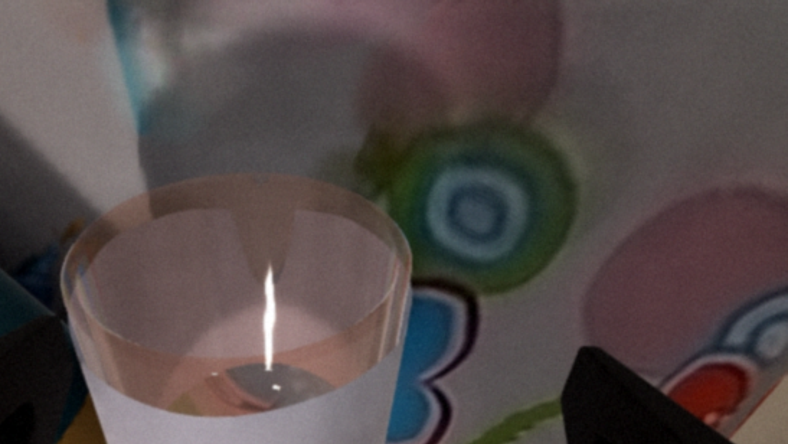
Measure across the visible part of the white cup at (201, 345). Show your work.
Actual size ~ 6.1 cm
Edge pixels: (75, 345), (403, 345)
Apparent size = 403 - 75 = 328 px
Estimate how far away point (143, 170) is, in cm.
15.7
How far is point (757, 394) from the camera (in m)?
0.195
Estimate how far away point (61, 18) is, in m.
0.136
